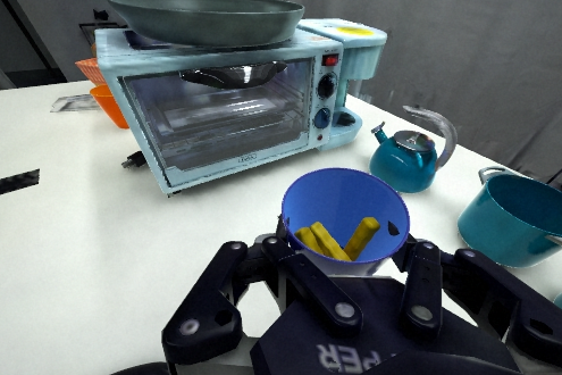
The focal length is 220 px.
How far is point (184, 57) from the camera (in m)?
0.247
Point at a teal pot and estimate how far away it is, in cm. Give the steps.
Location: (526, 219)
Edge pixels: (518, 268), (553, 187)
Span in pixels = √((553 - 518)² + (268 - 187)²) = 88 px
Physical span ≈ 12.5 cm
Distance = focal length × physical span / span in pixels = 220 × 12.5 / 88 = 31.2 cm
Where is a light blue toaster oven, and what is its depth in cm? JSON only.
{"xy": [204, 93], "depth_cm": 28.1}
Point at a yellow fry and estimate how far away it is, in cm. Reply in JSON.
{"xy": [355, 246], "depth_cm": 17.1}
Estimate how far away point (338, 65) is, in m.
0.361
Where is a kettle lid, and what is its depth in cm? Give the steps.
Location: (418, 143)
Edge pixels: (394, 136), (434, 146)
Span in pixels = √((434 - 394)² + (146 - 136)²) = 41 px
Physical span ≈ 6.8 cm
Distance = focal length × physical span / span in pixels = 220 × 6.8 / 41 = 36.5 cm
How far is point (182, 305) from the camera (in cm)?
7.8
